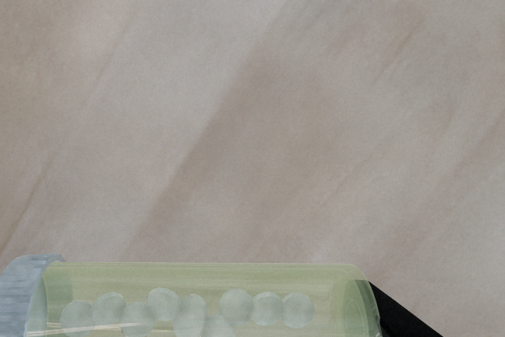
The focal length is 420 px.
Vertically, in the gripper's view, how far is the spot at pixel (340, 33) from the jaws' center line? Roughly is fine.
Should be 4 centimeters up.
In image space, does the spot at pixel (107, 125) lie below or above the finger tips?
The spot at pixel (107, 125) appears above the finger tips in the image.
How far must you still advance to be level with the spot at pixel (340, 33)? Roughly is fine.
10 centimeters more.
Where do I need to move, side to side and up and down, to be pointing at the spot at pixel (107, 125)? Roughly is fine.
Go 4 centimeters left and 1 centimeter up.
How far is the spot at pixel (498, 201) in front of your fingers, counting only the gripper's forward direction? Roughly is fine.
Estimated 8 centimeters.
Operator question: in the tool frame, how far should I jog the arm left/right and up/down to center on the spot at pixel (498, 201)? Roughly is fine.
You'd move 12 centimeters right and 2 centimeters down.
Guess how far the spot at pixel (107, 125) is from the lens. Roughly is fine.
Looks like 18 centimeters.
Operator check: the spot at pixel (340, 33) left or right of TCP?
My answer: right.
